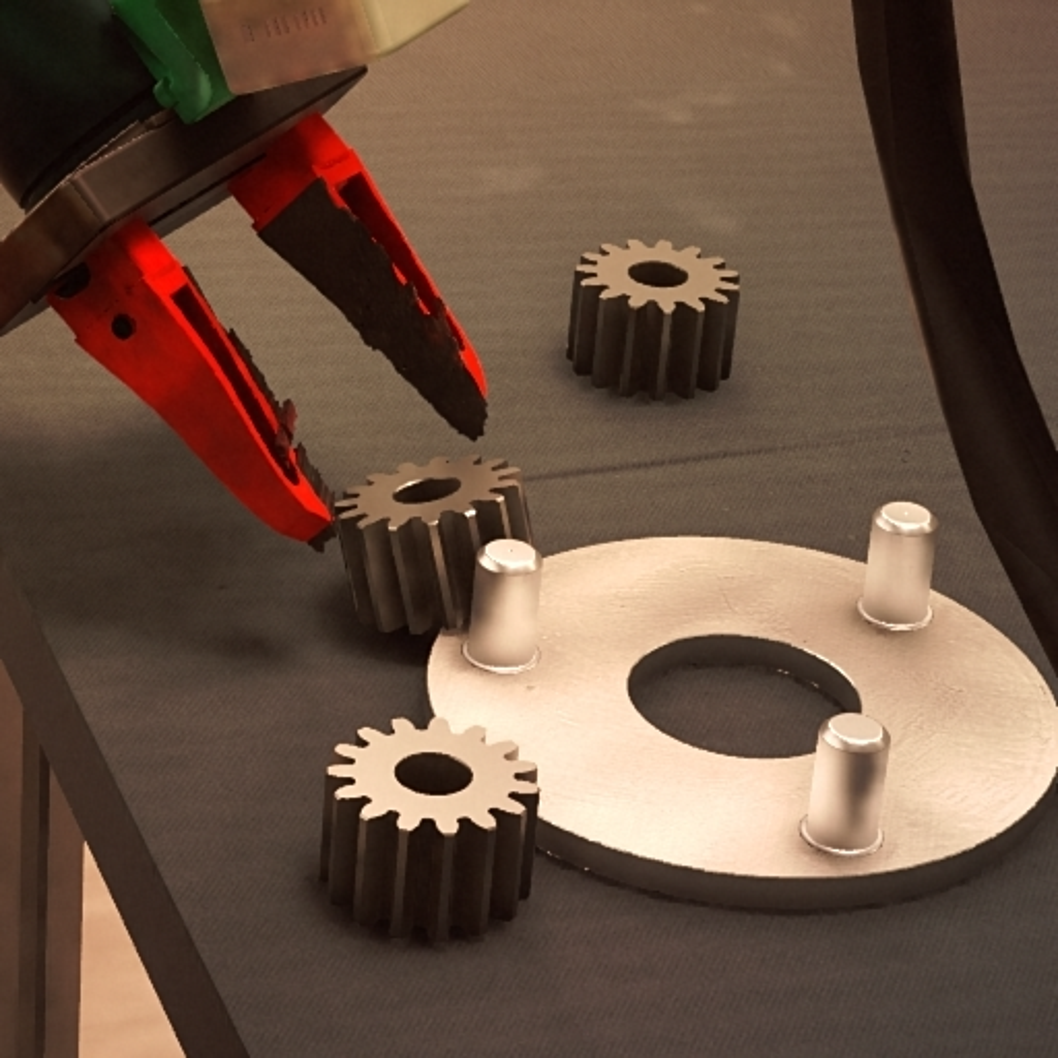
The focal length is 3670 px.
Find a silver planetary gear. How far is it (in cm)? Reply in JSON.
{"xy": [451, 819], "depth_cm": 70.9}
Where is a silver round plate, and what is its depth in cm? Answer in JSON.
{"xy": [707, 825], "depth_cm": 74.6}
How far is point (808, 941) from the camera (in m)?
0.728
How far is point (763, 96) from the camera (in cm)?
110.9
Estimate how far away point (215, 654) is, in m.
0.804
